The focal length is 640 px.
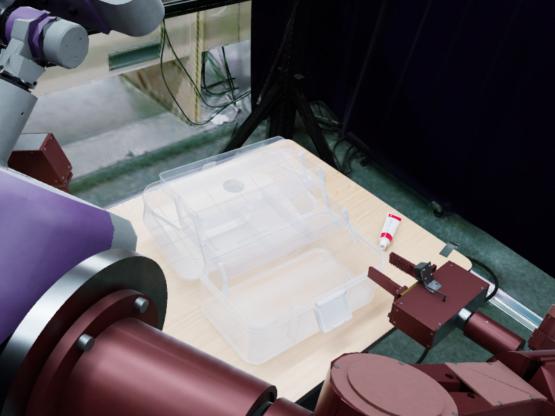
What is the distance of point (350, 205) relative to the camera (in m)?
1.47

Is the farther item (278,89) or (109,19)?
(278,89)

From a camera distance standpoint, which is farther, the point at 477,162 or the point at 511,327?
the point at 477,162

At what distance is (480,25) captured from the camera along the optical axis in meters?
2.10

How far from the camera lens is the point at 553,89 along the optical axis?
2014mm

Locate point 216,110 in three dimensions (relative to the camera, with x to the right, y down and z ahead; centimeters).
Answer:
(-27.1, -43.5, 290.0)

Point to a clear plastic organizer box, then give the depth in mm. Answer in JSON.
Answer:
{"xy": [265, 213], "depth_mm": 1227}

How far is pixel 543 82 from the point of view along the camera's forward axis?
203.2 centimetres

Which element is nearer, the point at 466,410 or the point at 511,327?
the point at 466,410

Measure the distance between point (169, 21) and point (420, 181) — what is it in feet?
3.65

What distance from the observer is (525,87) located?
209.5 centimetres

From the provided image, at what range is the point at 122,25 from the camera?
21.41 inches

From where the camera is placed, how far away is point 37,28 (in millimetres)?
524

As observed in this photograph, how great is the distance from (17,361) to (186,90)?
2359 mm

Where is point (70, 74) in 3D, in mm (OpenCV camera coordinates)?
(-702, -457, 2249)

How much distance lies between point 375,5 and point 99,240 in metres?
2.25

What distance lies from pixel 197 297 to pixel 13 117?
0.72 metres

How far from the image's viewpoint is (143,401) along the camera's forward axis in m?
0.41
